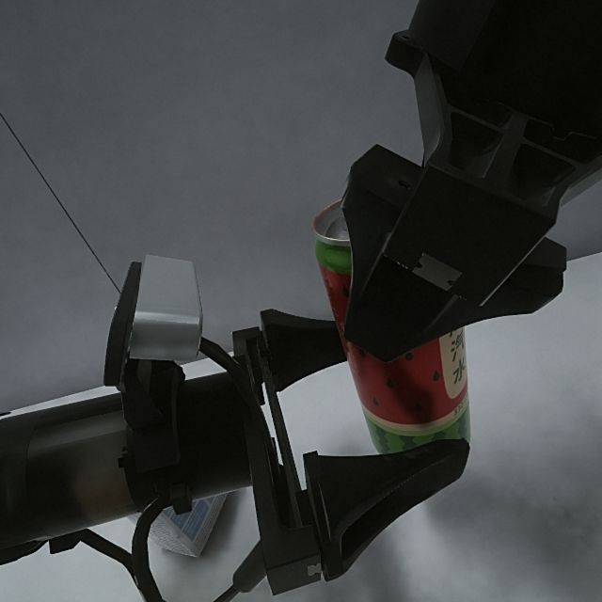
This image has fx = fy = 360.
### depth of the spot at pixel 102,499
Use centimetres. Tell me briefly.
Roughly 14.7 centimetres from the viewpoint.

### I want to know how far the spot at pixel 256,406 is from the spot at pixel 571,205. Use centimetres. Answer in a sentence.
I get 43.5 centimetres.

### At what distance from the camera does the spot at pixel 571,205 appear, in centimetres? Answer in a sentence.
The spot at pixel 571,205 sits about 40.2 centimetres away.

### the spot at pixel 325,382 further than 20 centimetres from cam
(yes/no)
Yes

### Say how far the spot at pixel 318,354 is from the spot at pixel 579,518. Use centimetres. Tell me briefly.
~20.0 centimetres

### Is the spot at pixel 579,518 at a shallower depth than the spot at pixel 241,367? (yes/no)
No

### Which is nearer in depth, the spot at pixel 318,354 or the spot at pixel 256,406? Answer in a sentence.
That would be the spot at pixel 256,406.

### Distance from the spot at pixel 102,499 to the spot at pixel 325,382, in centimetres? Tell me briefly.
26.8 centimetres

